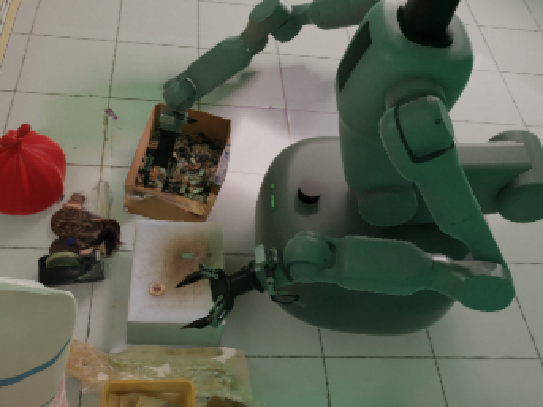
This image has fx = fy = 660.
Depth to the yellow plastic basket at (x=114, y=387), please. Report lengths in centimetres. A rough figure will do. 151
How far apart, point to point, are the cardboard box at (x=198, y=211) and the yellow plastic basket at (x=114, y=387) in centimetres? A rough figure will do. 54
Which one's nearer, pixel (x=307, y=148) or pixel (x=450, y=127)? pixel (x=450, y=127)
Distance of the red bag at (x=34, y=176) from the lens in centimetres? A rough figure will do. 176
